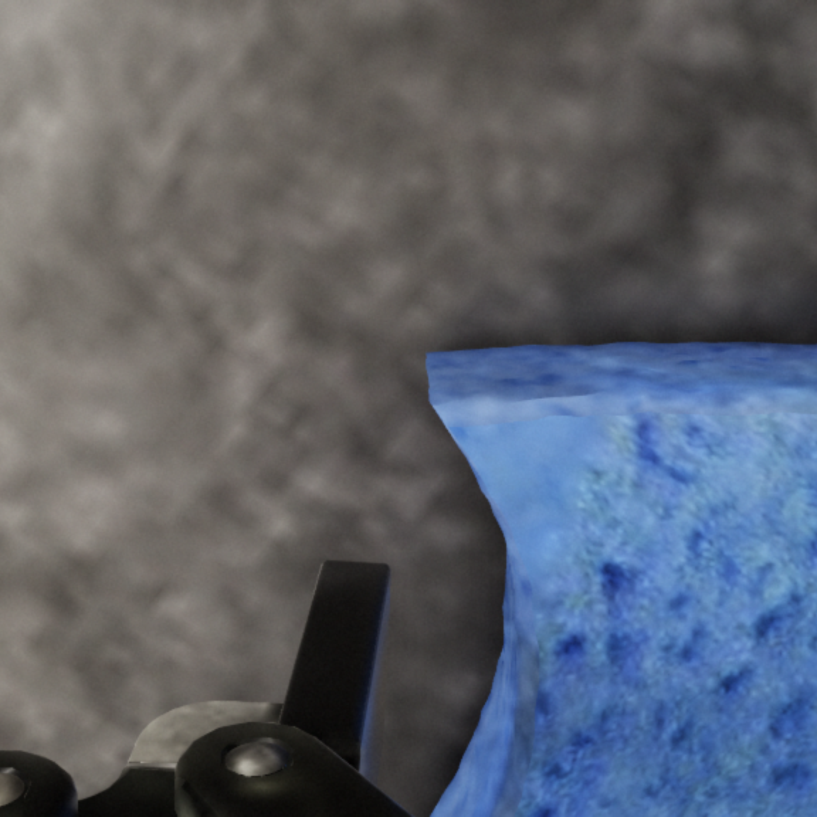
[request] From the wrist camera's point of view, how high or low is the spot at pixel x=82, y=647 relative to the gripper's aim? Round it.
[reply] down 1 cm
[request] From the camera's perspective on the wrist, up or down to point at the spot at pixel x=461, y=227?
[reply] up
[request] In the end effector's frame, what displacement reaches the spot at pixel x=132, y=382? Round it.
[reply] left 7 cm; up 2 cm; forward 1 cm
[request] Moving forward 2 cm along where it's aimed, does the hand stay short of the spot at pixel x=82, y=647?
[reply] no
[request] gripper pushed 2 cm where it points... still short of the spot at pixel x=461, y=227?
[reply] no
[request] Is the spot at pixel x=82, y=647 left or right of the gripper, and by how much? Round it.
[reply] left 8 cm
